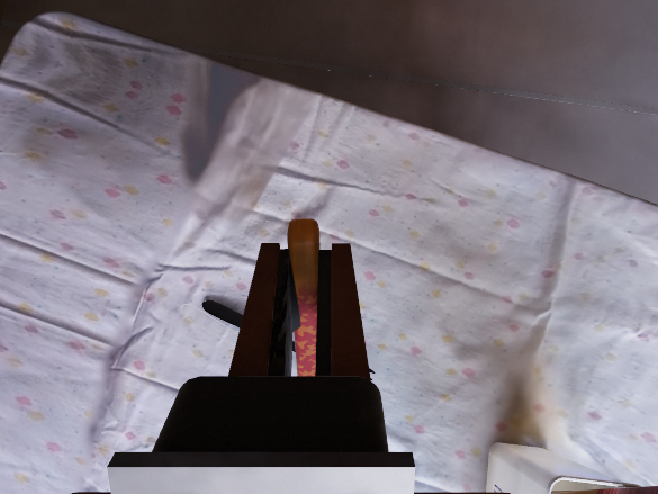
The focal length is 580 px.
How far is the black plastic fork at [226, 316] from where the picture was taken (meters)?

0.543 meters

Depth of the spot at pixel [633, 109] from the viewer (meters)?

1.360 meters

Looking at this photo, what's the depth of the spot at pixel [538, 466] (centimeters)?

41.0 centimeters

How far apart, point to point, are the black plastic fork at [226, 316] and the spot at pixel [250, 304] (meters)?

0.434 meters

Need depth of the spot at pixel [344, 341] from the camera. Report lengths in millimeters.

113 millimeters

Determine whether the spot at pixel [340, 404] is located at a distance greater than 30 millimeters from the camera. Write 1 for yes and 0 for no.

1

